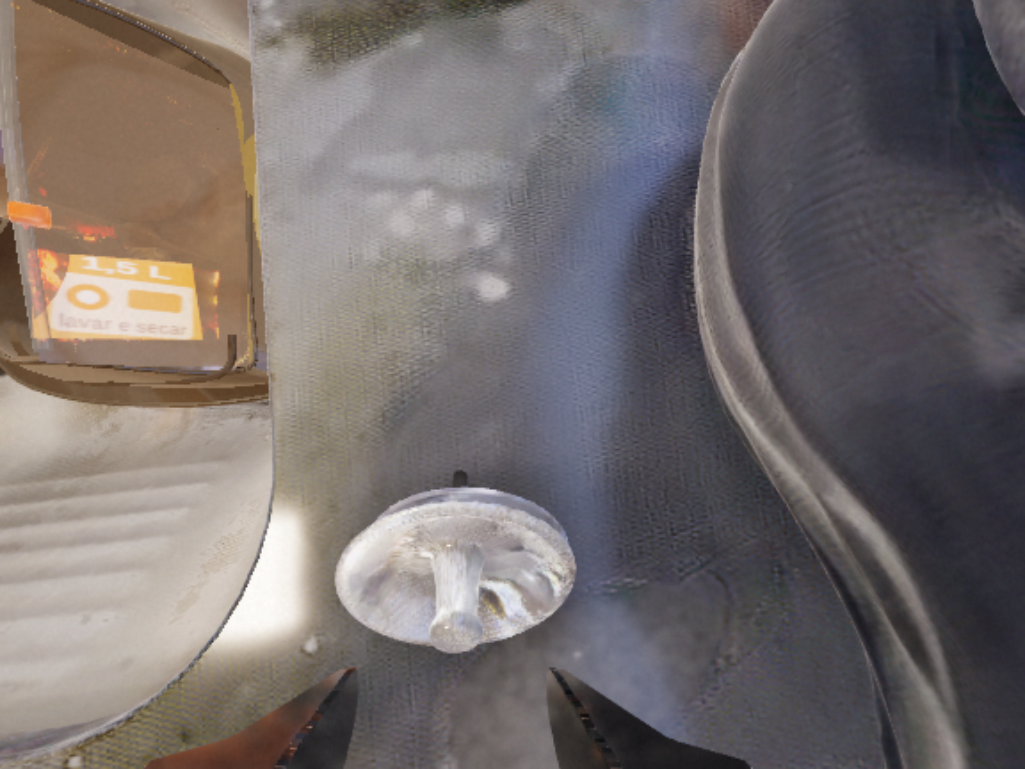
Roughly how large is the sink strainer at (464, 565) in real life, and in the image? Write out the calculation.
Physical span ≈ 5.7 cm
Endpoints: (359, 621), (553, 518)
Span in the image = √((553 − 359)² + (621 − 518)²) = 220 px
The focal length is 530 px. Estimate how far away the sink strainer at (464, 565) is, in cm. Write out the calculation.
Distance = focal length × physical span / span in the image = 530 × 5.7 / 220 = 13.7 cm
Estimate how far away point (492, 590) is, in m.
0.143
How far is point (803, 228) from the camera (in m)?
0.113
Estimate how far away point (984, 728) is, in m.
0.098
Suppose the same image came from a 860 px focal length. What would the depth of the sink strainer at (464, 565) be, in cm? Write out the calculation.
Distance = focal length × physical span / span in the image = 860 × 5.7 / 220 = 22.3 cm
